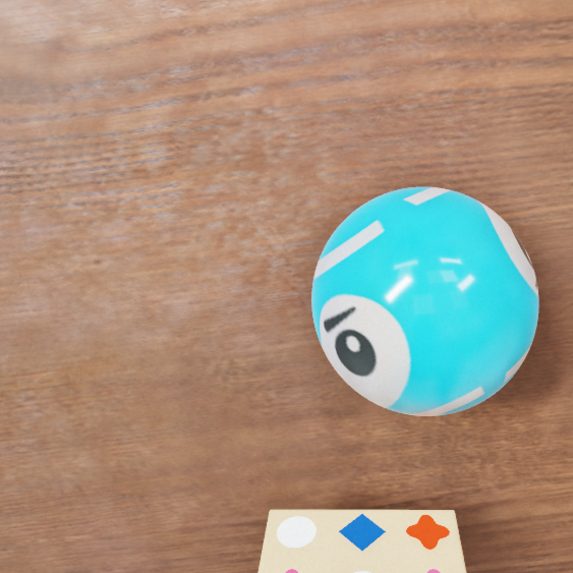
[INFO] the blue ball at (389, 310) to the spot at pixel (93, 513) straight line: 153 mm
[INFO] the blue ball at (389, 310) observed depth: 139 mm
[INFO] depth of the spot at pixel (7, 125): 190 mm
[INFO] camera depth of the spot at pixel (393, 50): 167 mm
